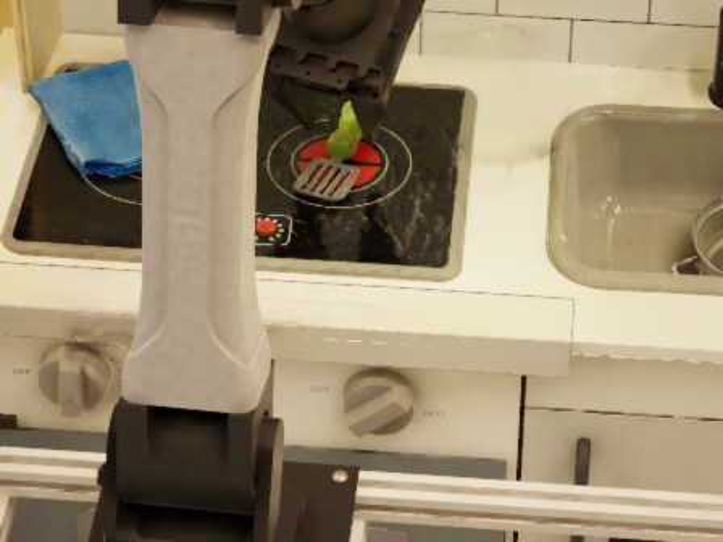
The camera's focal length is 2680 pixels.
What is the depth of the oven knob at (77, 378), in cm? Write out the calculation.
Physical size ≈ 4.5 cm
Edge pixels: (50, 346), (98, 403)
Size in pixels = √((98 - 50)² + (403 - 346)²) = 75 px
Depth = focal length × physical size / size in pixels = 2680 × 4.5 / 75 = 160.8 cm
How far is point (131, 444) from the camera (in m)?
1.288
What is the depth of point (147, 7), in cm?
119.5
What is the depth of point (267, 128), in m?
1.720
